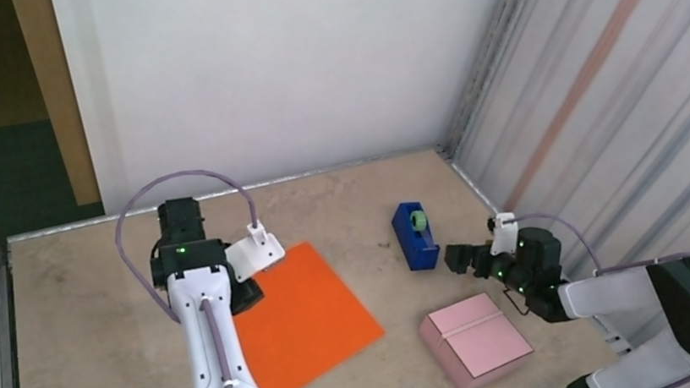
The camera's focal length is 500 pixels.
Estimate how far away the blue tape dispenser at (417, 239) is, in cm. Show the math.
Physical size ≈ 16.3 cm
Edge pixels: (402, 203), (429, 269)
Size in pixels = √((429 − 402)² + (269 − 203)²) = 71 px
Depth = focal length × physical size ÷ size in pixels = 500 × 16.3 ÷ 71 = 114.8 cm
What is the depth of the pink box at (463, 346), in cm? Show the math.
Physical size ≈ 15.7 cm
Edge pixels: (439, 364), (506, 317)
Size in pixels = √((506 − 439)² + (364 − 317)²) = 82 px
Depth = focal length × physical size ÷ size in pixels = 500 × 15.7 ÷ 82 = 95.7 cm
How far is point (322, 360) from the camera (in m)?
0.955
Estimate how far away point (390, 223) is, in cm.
121.9
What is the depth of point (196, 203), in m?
0.667
